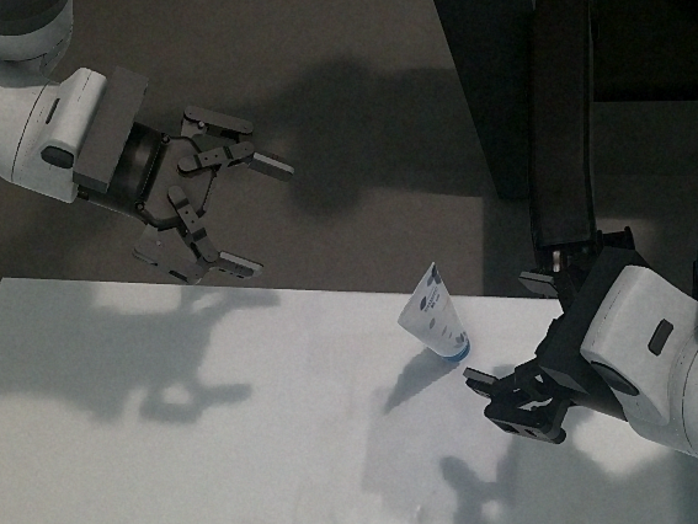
Q: Give the 3D distance separating the spot at [227, 37] and the spot at [240, 20]. Answer in m.
A: 0.06
Q: The spot at [529, 178] is how far from the camera in m?
A: 1.11
Q: Give the depth of the spot at [227, 37] relative to the camera. Answer in m.
A: 2.17
Q: What's the camera's distance to the spot at [325, 55] in m?
A: 2.04
Q: Tell me the distance from the viewpoint to the spot at [27, 448]. Answer in m.
A: 0.93
Q: How far into the scene is the spot at [198, 500], counting from the camera in m?
A: 0.85
Q: Tell me the distance between the camera and the spot at [240, 20]. Answer in m.
A: 2.18
